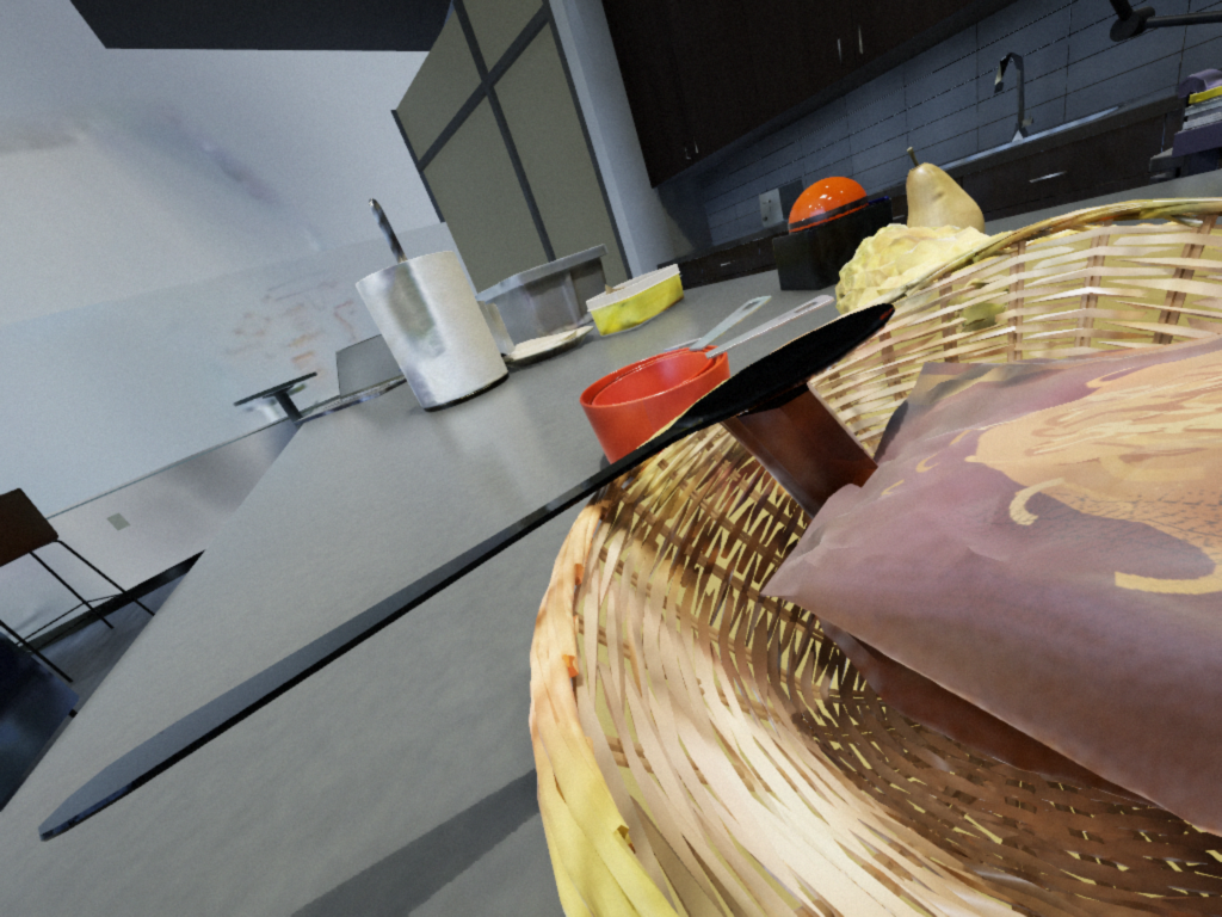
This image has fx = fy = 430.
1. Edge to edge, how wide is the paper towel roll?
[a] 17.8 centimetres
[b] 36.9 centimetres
[a]
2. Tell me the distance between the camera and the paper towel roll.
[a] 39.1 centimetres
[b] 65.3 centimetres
[b]
